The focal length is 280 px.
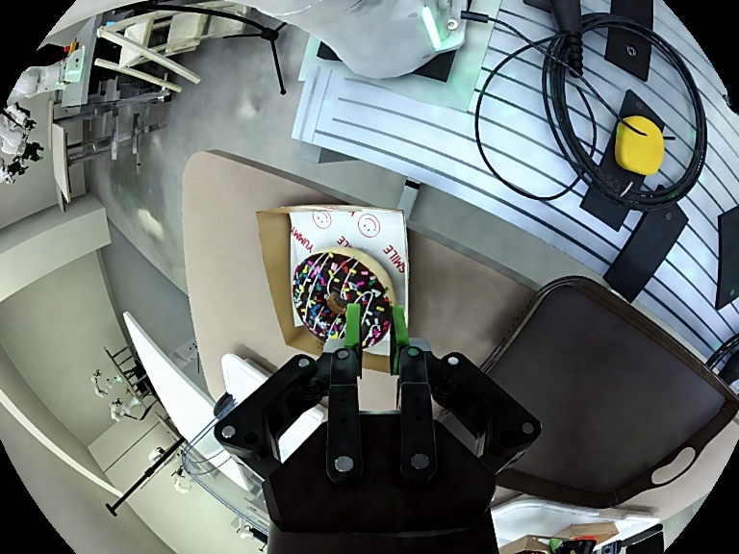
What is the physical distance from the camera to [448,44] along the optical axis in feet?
0.702

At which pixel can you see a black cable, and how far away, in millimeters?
(468, 16), 178 millimeters

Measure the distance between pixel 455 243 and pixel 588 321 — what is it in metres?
0.130

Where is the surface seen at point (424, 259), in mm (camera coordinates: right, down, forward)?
(44, -14, 216)

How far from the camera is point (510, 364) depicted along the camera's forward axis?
216 mm

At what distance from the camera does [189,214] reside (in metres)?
0.318

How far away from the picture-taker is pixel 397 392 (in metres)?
0.133

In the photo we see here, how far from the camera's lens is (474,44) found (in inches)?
8.66

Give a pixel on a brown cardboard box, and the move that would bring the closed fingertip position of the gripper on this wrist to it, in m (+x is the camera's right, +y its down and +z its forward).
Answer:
[278,239], offset (-0.087, -0.061, 0.071)

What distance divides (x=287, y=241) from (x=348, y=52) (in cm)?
19.9

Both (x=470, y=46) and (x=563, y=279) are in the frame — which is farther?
(x=470, y=46)

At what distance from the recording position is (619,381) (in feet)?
0.572

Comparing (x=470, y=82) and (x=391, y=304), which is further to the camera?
(x=470, y=82)

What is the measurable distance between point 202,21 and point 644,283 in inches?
60.36

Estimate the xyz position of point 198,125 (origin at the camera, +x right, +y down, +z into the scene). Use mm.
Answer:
(-1103, -978, 1372)

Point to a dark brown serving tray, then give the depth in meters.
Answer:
(581, 381), 0.192 meters

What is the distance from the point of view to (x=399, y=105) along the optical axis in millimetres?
289

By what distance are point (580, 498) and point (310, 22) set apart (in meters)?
0.635

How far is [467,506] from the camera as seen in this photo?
0.065 metres

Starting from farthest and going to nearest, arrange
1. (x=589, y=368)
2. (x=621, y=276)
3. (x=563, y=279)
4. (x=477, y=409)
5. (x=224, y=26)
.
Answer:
(x=224, y=26) > (x=621, y=276) > (x=589, y=368) > (x=563, y=279) > (x=477, y=409)

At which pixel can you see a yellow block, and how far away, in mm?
(647, 155), 164 mm
